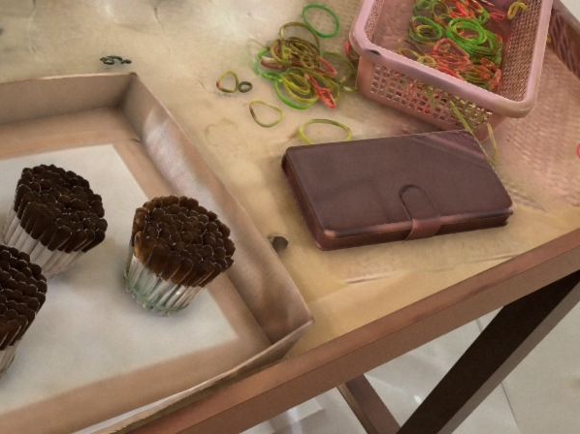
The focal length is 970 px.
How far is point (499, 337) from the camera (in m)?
1.05
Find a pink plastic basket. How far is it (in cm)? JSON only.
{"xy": [394, 27], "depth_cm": 89.3}
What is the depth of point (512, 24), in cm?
93.2
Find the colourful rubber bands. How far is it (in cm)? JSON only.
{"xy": [442, 62], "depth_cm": 87.0}
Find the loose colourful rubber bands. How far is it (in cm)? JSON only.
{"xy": [324, 76], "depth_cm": 83.2}
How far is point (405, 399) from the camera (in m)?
1.59
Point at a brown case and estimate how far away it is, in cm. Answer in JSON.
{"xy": [384, 186], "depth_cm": 75.3}
